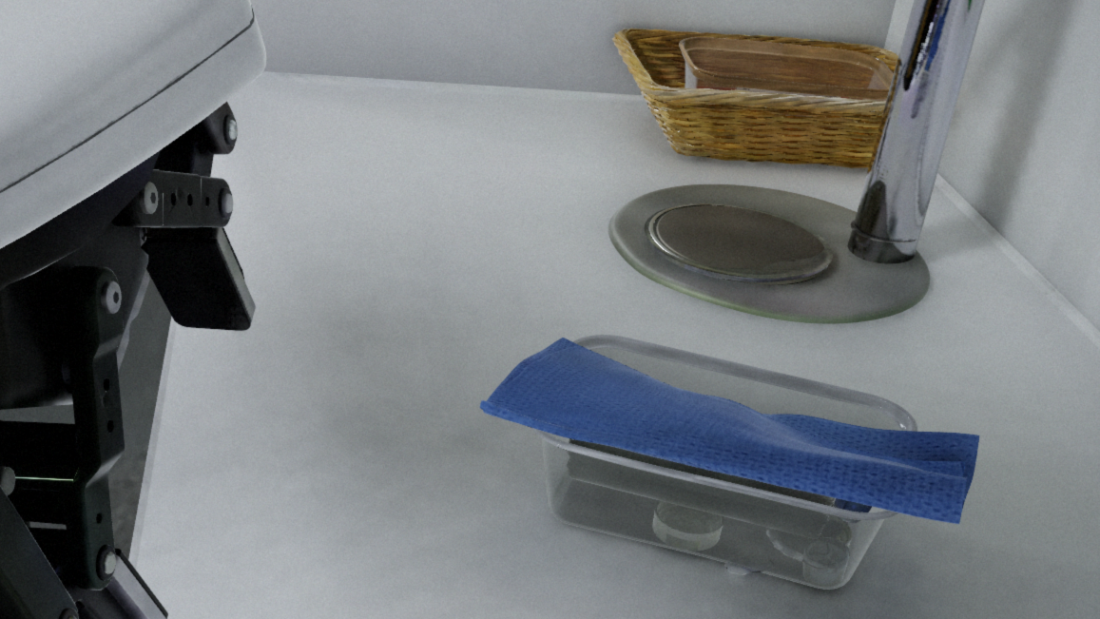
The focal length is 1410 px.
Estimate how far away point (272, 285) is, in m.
0.847
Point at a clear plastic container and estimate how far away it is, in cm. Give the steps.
Position in the image: (621, 487)
Edge pixels: (545, 478), (866, 552)
Apparent size = sqrt((866 - 545)**2 + (552 - 478)**2) = 329 px
Real size ~ 14.5 cm
Distance from the camera = focal length * real size / apparent size = 1410 * 14.5 / 329 = 62.1 cm
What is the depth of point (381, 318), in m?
0.825
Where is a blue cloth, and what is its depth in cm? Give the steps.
Position in the image: (859, 468)
Edge pixels: (508, 374), (970, 483)
Apparent size = sqrt((970 - 508)**2 + (483 - 374)**2) = 475 px
Real size ~ 19.5 cm
Distance from the camera = focal length * real size / apparent size = 1410 * 19.5 / 475 = 57.9 cm
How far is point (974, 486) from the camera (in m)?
0.729
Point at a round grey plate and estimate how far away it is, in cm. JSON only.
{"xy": [697, 235], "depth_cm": 95.7}
